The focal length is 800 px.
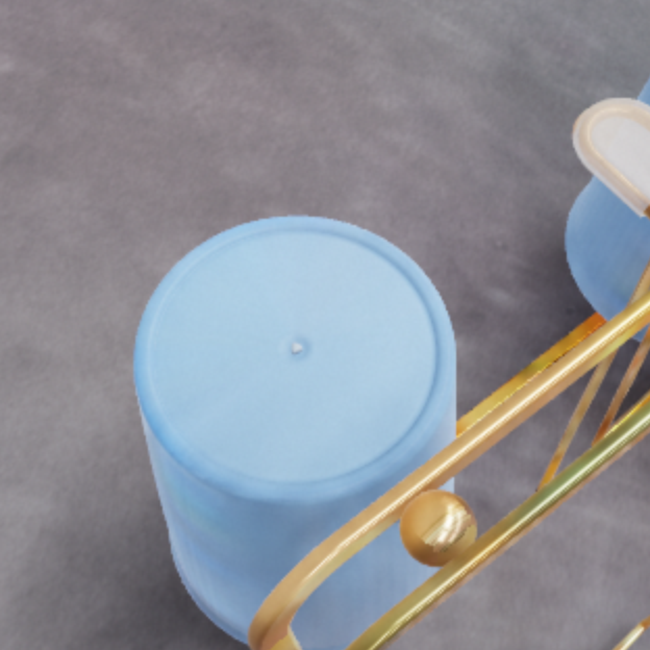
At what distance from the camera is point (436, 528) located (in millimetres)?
93

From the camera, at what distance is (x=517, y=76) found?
383 mm

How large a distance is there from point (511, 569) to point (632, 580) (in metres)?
0.040

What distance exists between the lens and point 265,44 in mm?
402

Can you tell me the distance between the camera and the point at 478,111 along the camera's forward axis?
14.67 inches

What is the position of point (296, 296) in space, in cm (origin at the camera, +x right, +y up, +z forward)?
(-0.5, 0.5, 14.6)

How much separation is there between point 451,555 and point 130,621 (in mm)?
197

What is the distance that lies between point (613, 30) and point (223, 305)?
32.6cm

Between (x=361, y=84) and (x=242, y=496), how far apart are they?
11.52 inches

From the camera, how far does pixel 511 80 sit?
0.382 metres

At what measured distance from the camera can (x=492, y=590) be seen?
0.842ft

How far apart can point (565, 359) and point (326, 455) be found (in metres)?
0.045

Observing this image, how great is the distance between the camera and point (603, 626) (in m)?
0.248

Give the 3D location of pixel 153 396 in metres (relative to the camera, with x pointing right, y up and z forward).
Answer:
(-0.029, -0.012, 0.137)

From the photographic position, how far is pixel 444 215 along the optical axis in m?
0.342

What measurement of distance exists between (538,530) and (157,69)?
0.274 m

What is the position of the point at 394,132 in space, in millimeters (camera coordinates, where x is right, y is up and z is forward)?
(32, 85, 368)

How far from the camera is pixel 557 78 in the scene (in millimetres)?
381
